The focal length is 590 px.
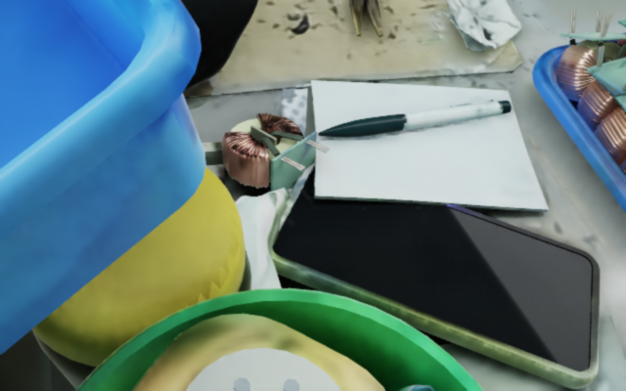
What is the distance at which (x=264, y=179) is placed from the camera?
0.994 ft

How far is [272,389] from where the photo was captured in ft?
0.48

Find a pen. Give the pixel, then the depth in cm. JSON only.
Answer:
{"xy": [448, 115], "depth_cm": 34.9}

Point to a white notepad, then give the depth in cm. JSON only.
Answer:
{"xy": [507, 180], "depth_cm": 33.3}

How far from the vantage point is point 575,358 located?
262mm

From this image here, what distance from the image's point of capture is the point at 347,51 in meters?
0.38

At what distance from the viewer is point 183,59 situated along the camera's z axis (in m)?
0.09

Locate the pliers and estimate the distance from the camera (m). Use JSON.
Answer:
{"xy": [368, 7], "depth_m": 0.399}

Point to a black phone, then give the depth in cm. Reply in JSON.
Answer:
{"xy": [365, 251], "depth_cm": 28.5}

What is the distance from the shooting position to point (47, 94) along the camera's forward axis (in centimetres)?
15.0

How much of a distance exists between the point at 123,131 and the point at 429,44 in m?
0.34

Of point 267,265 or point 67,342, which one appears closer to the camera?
point 67,342

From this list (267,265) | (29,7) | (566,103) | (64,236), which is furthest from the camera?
(566,103)

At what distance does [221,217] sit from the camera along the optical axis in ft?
0.64

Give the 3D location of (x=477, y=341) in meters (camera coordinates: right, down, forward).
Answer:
(0.073, 0.065, 0.260)

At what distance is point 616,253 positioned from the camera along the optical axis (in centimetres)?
31.8

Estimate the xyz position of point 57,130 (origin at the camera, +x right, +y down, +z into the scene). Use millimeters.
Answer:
(-38, -10, 86)

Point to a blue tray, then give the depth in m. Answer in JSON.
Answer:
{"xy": [571, 116], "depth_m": 0.338}

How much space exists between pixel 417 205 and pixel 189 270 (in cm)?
15.9

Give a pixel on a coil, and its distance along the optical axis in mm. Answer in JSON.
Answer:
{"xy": [269, 157], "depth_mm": 295}

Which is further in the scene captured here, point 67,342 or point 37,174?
point 67,342

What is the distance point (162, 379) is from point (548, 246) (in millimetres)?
227

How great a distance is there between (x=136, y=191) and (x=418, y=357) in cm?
9.5
